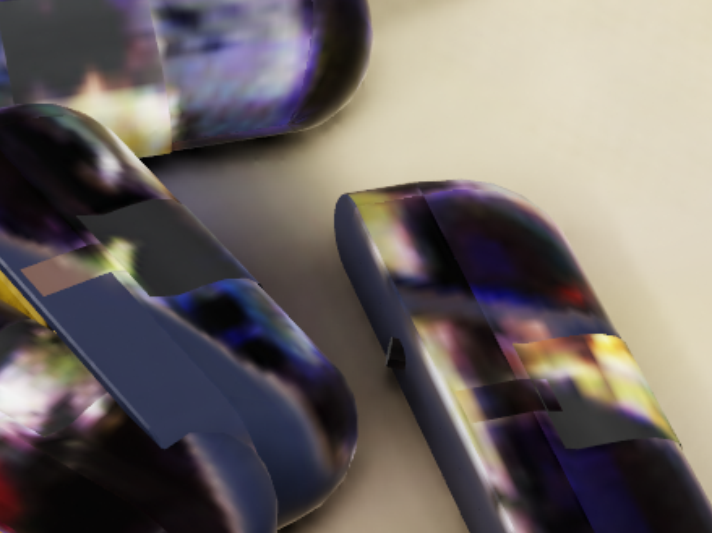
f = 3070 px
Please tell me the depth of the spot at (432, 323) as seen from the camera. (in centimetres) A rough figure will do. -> 48 cm
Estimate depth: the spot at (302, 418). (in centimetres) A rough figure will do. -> 46 cm
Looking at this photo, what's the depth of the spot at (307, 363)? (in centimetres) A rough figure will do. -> 47 cm
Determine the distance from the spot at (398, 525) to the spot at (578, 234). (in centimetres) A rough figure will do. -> 7 cm
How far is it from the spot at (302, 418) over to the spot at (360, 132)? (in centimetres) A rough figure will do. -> 9 cm
